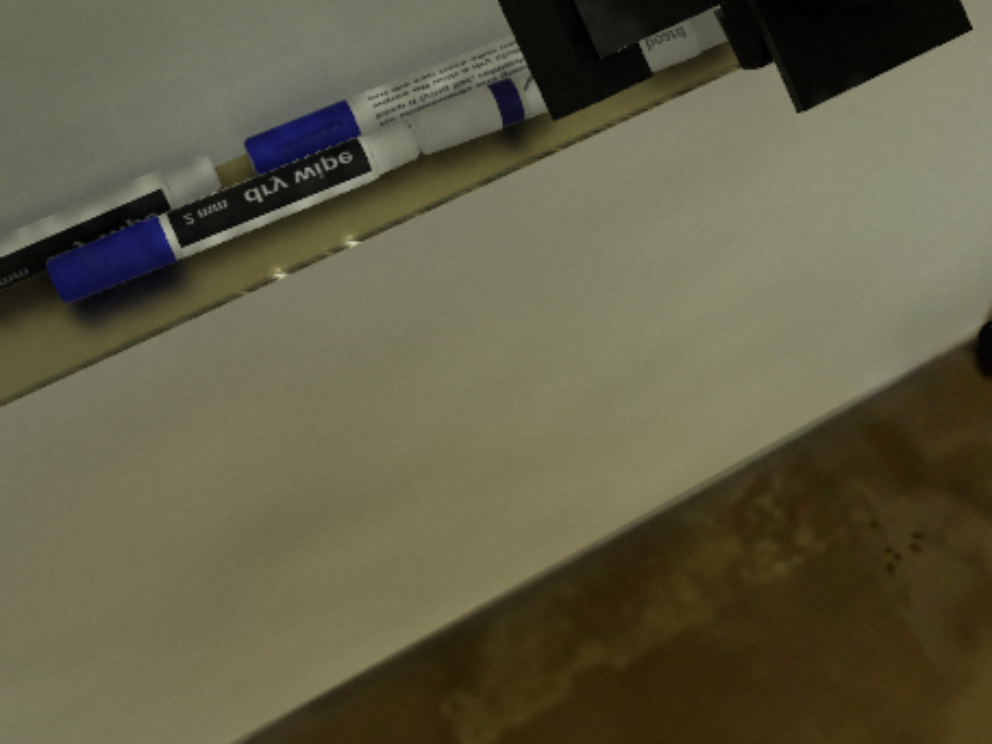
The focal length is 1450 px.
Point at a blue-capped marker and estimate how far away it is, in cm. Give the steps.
Position in the image: (283, 188)
Opposite edges: (167, 237), (415, 138)
Apparent size = √((415 - 167)² + (237 - 138)²) = 267 px
Real size ≈ 9.6 cm
Depth = focal length · real size / apparent size = 1450 · 9.6 / 267 = 52.1 cm
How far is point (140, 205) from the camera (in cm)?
53.0
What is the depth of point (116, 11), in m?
0.470
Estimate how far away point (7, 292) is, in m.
0.526
